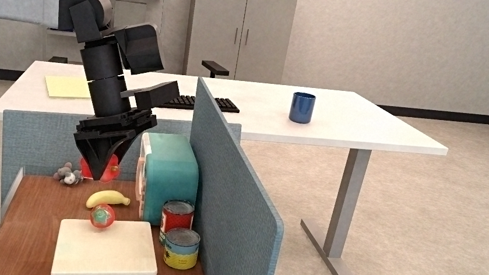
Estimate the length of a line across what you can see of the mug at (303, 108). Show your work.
Real span ≈ 7.8 cm
Edge pixels: (290, 105), (312, 110)
Span in pixels = √((312 − 290)² + (110 − 105)²) = 23 px
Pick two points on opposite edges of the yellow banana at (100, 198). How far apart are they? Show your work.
Real span ≈ 8.3 cm
Edge pixels: (87, 200), (124, 197)
Span in pixels = √((124 − 87)² + (200 − 197)²) = 37 px
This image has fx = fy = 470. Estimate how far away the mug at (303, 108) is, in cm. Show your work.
Distance from the camera = focal length × real span / span in pixels = 470 × 7.8 / 23 = 159.4 cm
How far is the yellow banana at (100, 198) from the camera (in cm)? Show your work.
Distance from the camera = focal length × real span / span in pixels = 470 × 8.3 / 37 = 105.4 cm
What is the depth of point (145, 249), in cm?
74.3
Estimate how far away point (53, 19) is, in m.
0.663
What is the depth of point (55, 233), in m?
0.936
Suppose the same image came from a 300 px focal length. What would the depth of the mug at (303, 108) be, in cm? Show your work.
Distance from the camera = focal length × real span / span in pixels = 300 × 7.8 / 23 = 101.7 cm
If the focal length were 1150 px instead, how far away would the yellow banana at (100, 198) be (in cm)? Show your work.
Distance from the camera = focal length × real span / span in pixels = 1150 × 8.3 / 37 = 258.0 cm
